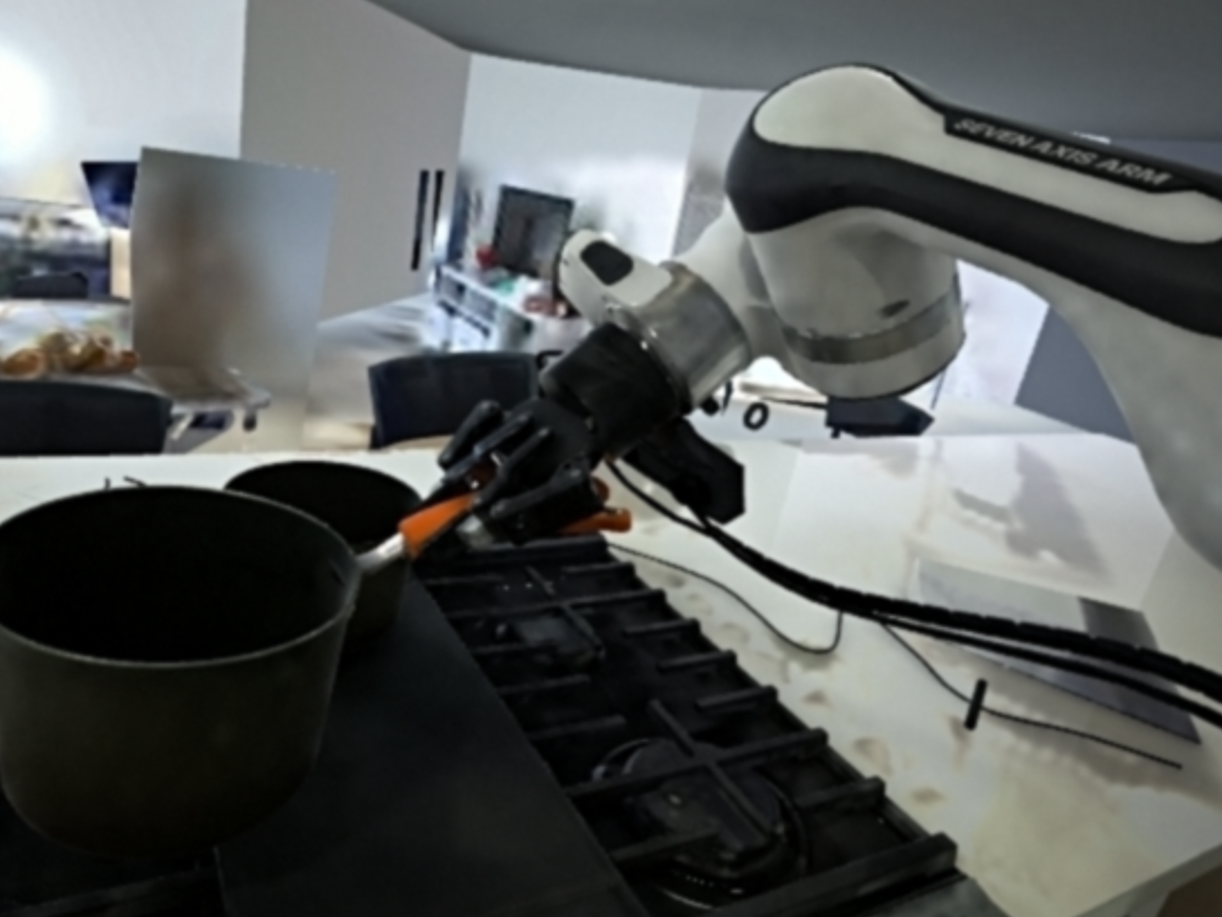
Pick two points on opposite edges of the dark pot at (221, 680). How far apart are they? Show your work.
Actual size ≈ 20.7 cm
Edges: (221, 490), (221, 845)
Size in the image = 845 − 490 = 355 px
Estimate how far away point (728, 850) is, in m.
0.595
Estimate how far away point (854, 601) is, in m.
0.505
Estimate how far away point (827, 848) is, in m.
0.644
